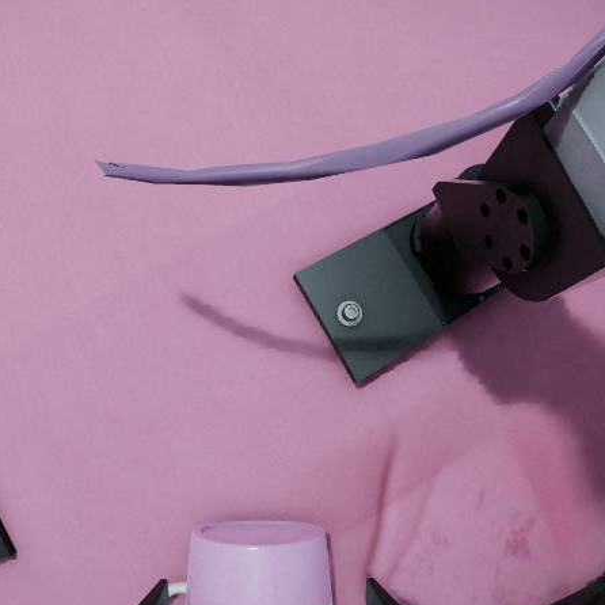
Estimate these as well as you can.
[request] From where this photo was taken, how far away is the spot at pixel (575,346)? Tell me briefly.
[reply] The camera is 27.0 cm from the spot at pixel (575,346).
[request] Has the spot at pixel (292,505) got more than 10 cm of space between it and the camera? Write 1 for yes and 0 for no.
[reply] 1
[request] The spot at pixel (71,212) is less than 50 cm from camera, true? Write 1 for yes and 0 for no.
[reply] 1
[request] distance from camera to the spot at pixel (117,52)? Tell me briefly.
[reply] Roughly 29.4 cm from the viewpoint.
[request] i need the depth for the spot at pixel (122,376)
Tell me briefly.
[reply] The depth is 23.4 cm.
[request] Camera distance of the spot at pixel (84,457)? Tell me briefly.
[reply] It's about 21.9 cm away.
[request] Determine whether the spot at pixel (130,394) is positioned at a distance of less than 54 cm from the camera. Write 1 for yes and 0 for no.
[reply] 1
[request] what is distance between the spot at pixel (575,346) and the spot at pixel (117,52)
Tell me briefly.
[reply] Around 44.1 cm.
